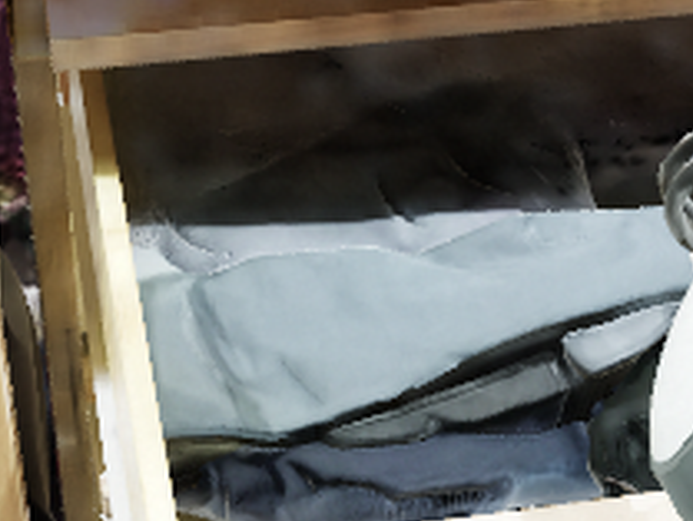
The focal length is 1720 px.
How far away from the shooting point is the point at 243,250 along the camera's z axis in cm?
88.3

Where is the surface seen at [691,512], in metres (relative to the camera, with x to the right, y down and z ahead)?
(0.083, 0.060, 0.413)

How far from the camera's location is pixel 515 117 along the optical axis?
982mm

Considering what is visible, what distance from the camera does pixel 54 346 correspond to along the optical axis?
3.200ft

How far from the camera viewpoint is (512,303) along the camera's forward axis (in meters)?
0.823

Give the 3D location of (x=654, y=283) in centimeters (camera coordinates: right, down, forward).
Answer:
(14.9, 1.1, 83.6)

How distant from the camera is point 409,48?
3.325ft

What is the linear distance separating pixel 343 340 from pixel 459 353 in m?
0.058

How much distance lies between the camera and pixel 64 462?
105.2 centimetres

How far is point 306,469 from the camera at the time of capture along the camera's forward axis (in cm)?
82.7

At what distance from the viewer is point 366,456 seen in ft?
2.713

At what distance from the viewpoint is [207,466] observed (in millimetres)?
836

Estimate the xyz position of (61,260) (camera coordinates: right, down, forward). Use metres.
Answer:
(-0.155, 0.000, 0.928)
